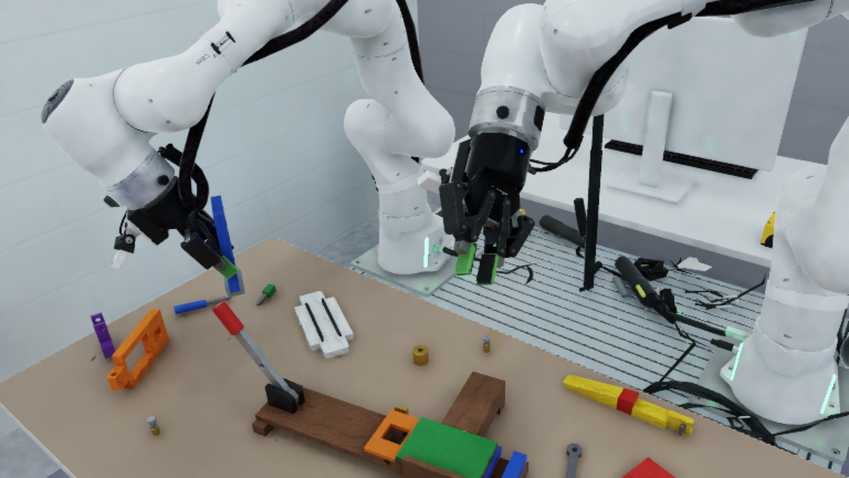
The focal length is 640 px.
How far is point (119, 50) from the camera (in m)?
2.112
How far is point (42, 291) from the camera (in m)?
2.135
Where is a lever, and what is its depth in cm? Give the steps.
Pixel: (222, 308)
Edge pixels: (217, 304), (285, 390)
Apparent size = √((285 − 217)² + (390 − 304)²) = 110 px
Physical size ≈ 15.7 cm
Distance = focal length × physical size ÷ apparent size = 640 × 15.7 ÷ 110 = 91.3 cm
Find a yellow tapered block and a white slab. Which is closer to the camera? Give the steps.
Yellow tapered block: pixel (628, 403), depth ≈ 92.1 cm
White slab: pixel (329, 338), depth ≈ 109.4 cm
Comparison: 92.1 < 109.4
Closer: yellow tapered block
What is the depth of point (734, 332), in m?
1.184
